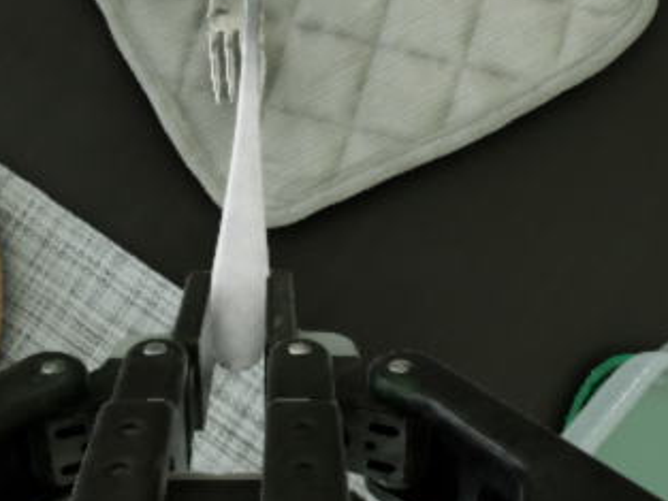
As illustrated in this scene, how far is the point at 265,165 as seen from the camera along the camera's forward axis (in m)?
0.301

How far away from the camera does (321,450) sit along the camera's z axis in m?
0.108

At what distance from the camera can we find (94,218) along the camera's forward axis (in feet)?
1.013

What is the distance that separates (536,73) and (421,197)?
0.069 m

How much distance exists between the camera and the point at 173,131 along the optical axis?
29.9 centimetres

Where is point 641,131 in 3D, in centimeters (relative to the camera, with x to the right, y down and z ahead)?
(13.0, -5.2, 32.8)

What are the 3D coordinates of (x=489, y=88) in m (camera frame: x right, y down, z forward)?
(0.063, -0.067, 0.307)

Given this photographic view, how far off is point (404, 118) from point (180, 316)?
17.3cm

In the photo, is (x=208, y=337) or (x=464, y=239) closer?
(x=208, y=337)

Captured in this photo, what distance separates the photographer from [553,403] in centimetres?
31.9

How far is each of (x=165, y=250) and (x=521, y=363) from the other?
157 millimetres

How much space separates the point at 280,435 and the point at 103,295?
0.704 ft

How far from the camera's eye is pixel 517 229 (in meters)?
0.322

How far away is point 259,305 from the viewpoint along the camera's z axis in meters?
0.172

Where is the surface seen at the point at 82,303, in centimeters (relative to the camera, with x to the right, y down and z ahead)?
(-10.6, 2.2, 30.5)

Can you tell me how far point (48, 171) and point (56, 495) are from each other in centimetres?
20.4

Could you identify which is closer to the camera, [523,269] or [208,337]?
[208,337]

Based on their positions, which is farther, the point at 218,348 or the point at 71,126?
the point at 71,126

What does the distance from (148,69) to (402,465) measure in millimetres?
219

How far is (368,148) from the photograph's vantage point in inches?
11.92

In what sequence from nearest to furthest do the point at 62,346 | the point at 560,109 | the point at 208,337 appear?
the point at 208,337, the point at 62,346, the point at 560,109

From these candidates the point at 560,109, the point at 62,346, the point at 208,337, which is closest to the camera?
the point at 208,337

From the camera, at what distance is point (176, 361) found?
0.136 meters
